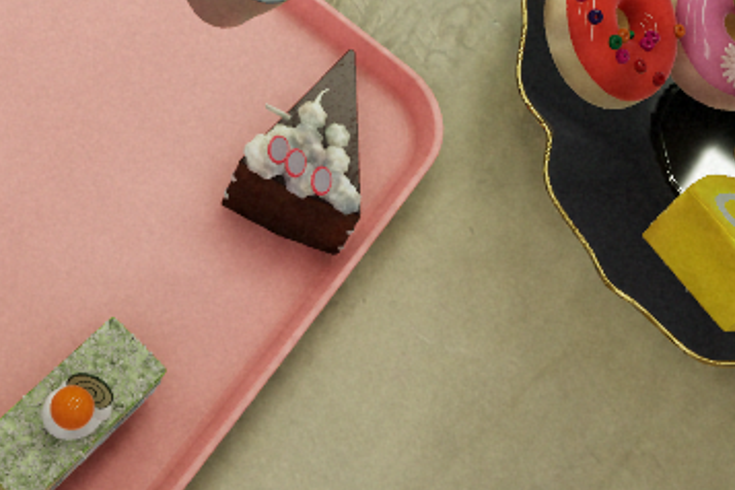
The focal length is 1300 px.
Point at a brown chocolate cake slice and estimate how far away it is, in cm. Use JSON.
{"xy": [289, 186], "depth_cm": 47.2}
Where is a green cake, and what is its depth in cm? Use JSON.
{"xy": [33, 468], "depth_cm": 40.2}
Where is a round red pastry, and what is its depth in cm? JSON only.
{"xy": [618, 42], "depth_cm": 52.1}
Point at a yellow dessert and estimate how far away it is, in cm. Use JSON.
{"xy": [723, 235], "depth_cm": 49.8}
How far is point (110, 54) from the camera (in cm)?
51.1
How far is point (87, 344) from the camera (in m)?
0.425
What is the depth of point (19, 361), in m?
0.447
